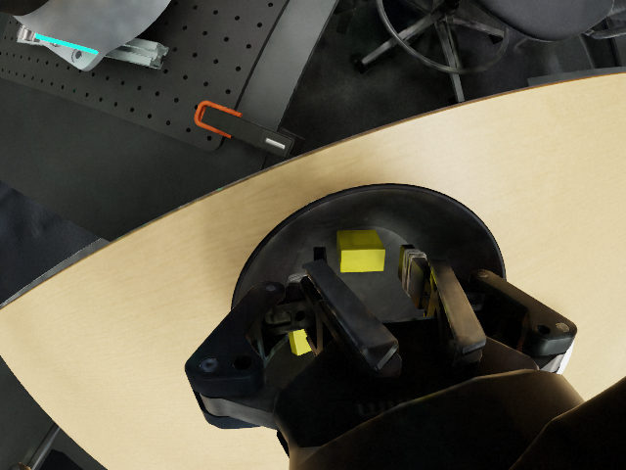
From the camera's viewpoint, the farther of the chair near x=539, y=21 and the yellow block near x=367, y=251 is the chair.
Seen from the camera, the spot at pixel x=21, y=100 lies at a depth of 24.5 cm.
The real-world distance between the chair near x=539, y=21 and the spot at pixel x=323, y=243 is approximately 52.3 cm.
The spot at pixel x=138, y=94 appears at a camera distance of 25.3 cm.
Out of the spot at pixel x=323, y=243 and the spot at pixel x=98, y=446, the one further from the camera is the spot at pixel x=98, y=446.
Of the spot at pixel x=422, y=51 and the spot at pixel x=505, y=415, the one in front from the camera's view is the spot at pixel x=505, y=415.
